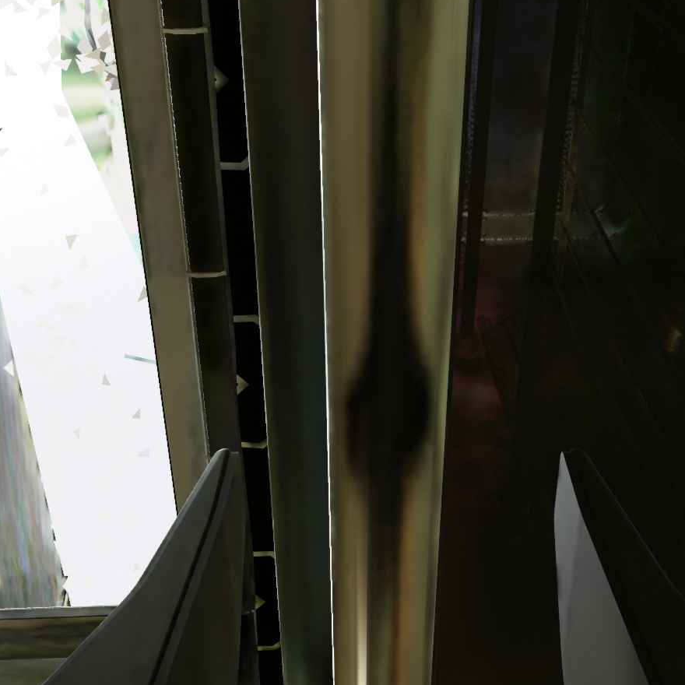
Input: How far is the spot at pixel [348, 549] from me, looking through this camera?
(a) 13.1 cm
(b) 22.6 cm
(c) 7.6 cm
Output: (a)
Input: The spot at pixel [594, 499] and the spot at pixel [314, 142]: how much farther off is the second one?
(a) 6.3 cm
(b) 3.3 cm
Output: (b)
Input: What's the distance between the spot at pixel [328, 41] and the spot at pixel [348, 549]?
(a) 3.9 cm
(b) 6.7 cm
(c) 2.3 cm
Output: (b)
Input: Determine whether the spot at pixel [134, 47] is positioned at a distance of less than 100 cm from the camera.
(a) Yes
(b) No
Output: (a)
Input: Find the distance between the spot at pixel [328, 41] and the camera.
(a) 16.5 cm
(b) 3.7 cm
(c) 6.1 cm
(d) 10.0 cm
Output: (d)
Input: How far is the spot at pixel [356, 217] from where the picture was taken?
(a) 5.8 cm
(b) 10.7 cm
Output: (b)
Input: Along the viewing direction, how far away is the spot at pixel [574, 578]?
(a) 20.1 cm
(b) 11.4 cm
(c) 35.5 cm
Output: (b)
